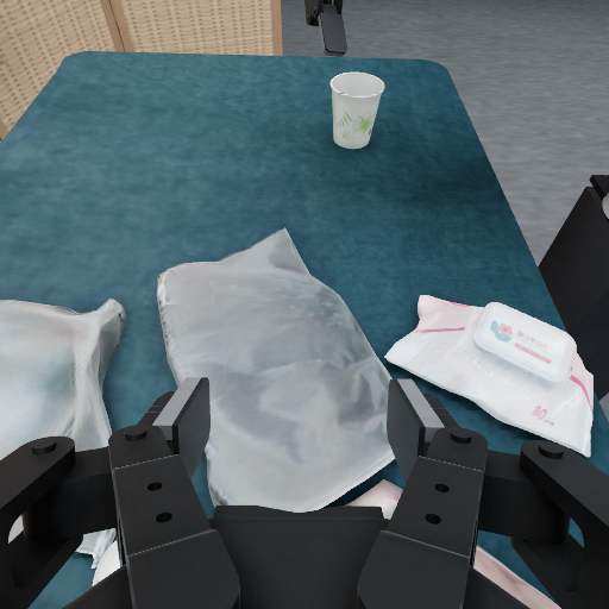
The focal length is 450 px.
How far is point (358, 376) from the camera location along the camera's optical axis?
1.173ft

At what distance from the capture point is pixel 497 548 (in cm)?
32.3

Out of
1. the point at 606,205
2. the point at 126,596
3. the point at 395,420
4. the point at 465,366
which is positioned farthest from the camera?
the point at 606,205

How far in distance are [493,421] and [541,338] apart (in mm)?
81

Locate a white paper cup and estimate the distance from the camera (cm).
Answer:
(355,118), 60.9 cm

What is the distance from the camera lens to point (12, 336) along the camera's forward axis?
368 mm

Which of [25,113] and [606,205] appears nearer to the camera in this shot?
[606,205]

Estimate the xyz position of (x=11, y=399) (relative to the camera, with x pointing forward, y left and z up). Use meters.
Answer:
(0.333, 0.216, -0.070)

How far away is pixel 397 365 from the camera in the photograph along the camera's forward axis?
0.42m

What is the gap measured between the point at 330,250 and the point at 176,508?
1.496 ft

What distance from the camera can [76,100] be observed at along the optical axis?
725mm

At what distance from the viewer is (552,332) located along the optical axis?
37.9cm

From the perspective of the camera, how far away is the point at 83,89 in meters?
0.75

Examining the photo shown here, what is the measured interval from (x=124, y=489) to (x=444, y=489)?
5.6 centimetres

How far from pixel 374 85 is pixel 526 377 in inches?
17.92

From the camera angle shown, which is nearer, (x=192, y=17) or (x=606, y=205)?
(x=606, y=205)

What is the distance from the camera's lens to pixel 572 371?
365 millimetres

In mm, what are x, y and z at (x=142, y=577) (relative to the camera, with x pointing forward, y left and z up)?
(56, 20, -34)
